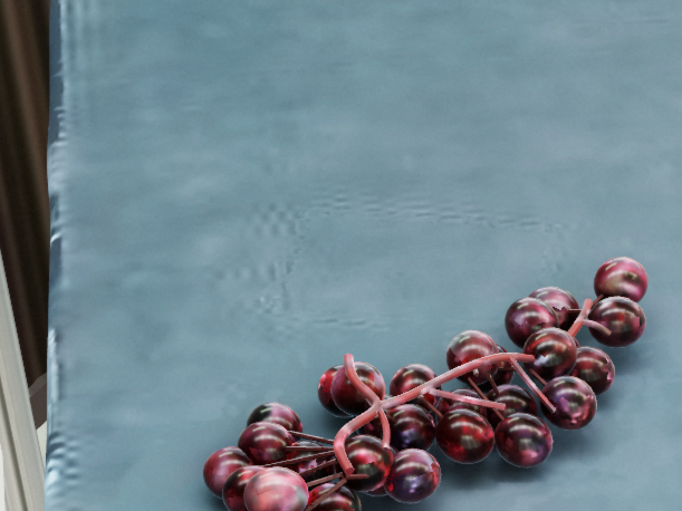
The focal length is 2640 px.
I'd like the distance from the camera to point (348, 376). (Unit: metres)
0.839 m

If I'm looking through this camera, how far away is point (455, 412), in metres?
0.836 m

Need depth of point (591, 366) from the camera. (Unit: metres)
0.859 m

